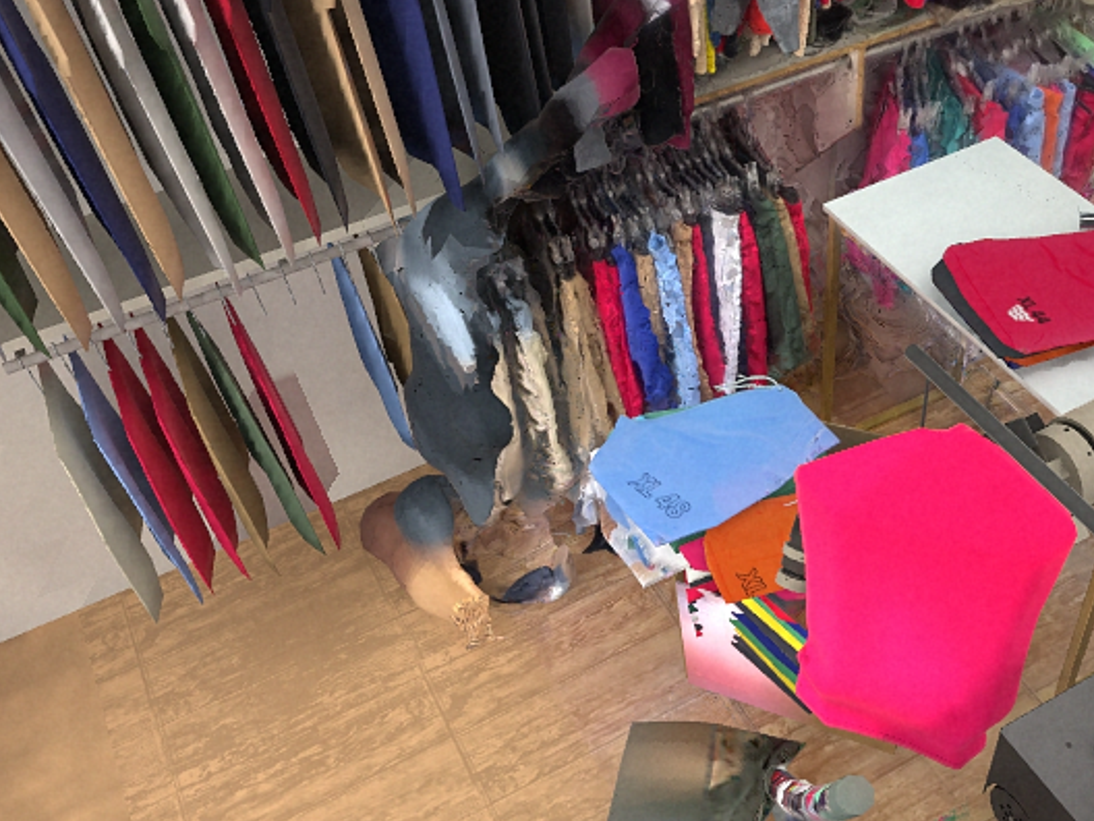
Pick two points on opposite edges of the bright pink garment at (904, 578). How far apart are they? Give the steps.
Real span ≈ 28.1 cm
Opposite edges: (802, 540), (1035, 627)
Span in pixels = √((1035 − 802)² + (627 − 540)²) = 249 px
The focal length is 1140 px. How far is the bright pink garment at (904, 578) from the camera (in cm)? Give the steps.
Depth = focal length × real span / span in pixels = 1140 × 28.1 / 249 = 128.7 cm
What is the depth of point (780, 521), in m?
2.082
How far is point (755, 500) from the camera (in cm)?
211.4
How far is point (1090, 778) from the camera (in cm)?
200.5
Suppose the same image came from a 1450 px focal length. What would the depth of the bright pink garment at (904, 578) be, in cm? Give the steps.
Depth = focal length × real span / span in pixels = 1450 × 28.1 / 249 = 163.6 cm
